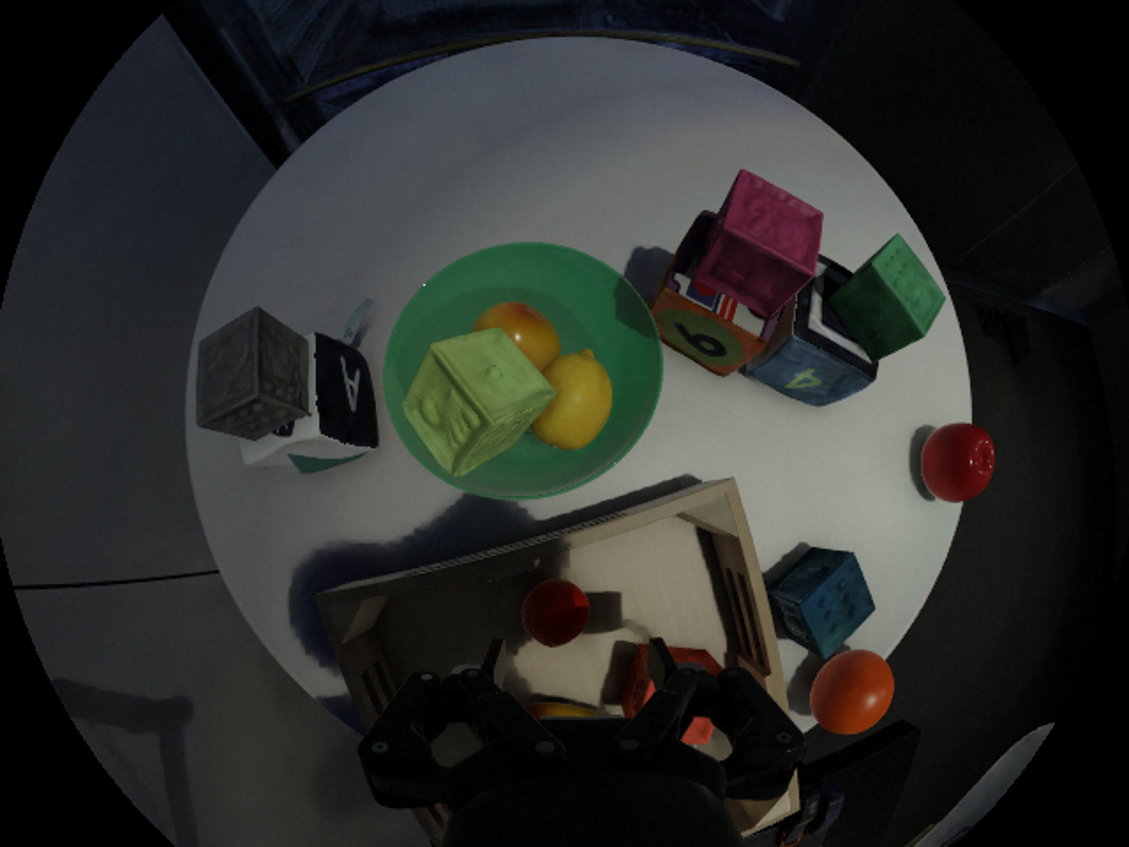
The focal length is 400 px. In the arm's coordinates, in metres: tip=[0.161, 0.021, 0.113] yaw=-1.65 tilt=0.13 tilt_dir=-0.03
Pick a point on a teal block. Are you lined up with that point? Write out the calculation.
Teal block: pixel (817, 616)
Where the gripper would land: (575, 628)
Offset right in the image ≈ 0.162 m
Offset up in the image ≈ -0.007 m (measured in the arm's xy plane; from this camera angle, the point appears above the landing spot)
Image right, in the arm's axes = (cos(yaw), sin(yaw)) = (cos(-1.65), sin(-1.65)) = (-0.079, -0.997)
Image up, in the arm's axes = (-sin(yaw), cos(yaw)) = (0.997, -0.079)
Move = offset right × image right + offset up × image up = 0.162 × (-0.079, -0.997) + (-0.007) × (0.997, -0.079) = (-0.020, -0.161) m
Goal = tip + move = (0.161, 0.021) + (-0.020, -0.161) = (0.141, -0.140) m
Length of the move = √((-0.020)² + (-0.161)²) = 0.162 m
Lined up (within 0.02 m)? 0.162 ≥ 0.02, so no
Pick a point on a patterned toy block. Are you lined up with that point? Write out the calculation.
Patterned toy block: pixel (339, 408)
Where the gripper would land: (575, 628)
Offset right in the image ≈ -0.150 m
Offset up in the image ≈ 0.134 m
Image right, in the arm's axes = (cos(yaw), sin(yaw)) = (cos(-1.65), sin(-1.65)) = (-0.079, -0.997)
Image up, in the arm's axes = (-sin(yaw), cos(yaw)) = (0.997, -0.079)
Move = offset right × image right + offset up × image up = -0.150 × (-0.079, -0.997) + 0.134 × (0.997, -0.079) = (0.145, 0.139) m
Goal = tip + move = (0.161, 0.021) + (0.145, 0.139) = (0.306, 0.160) m
Length of the move = √(0.145² + 0.139²) = 0.201 m
Lined up (within 0.02 m)? 0.201 ≥ 0.02, so no
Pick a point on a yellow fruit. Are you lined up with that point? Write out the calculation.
Yellow fruit: pixel (581, 376)
Where the gripper would land: (575, 628)
Offset right in the image ≈ 0.004 m
Offset up in the image ≈ 0.151 m
Image right, in the arm's axes = (cos(yaw), sin(yaw)) = (cos(-1.65), sin(-1.65)) = (-0.079, -0.997)
Image up, in the arm's axes = (-sin(yaw), cos(yaw)) = (0.997, -0.079)
Move = offset right × image right + offset up × image up = 0.004 × (-0.079, -0.997) + 0.151 × (0.997, -0.079) = (0.150, -0.016) m
Goal = tip + move = (0.161, 0.021) + (0.150, -0.016) = (0.311, 0.005) m
Length of the move = √(0.150² + (-0.016)²) = 0.151 m
Lined up (within 0.02 m)? 0.151 ≥ 0.02, so no
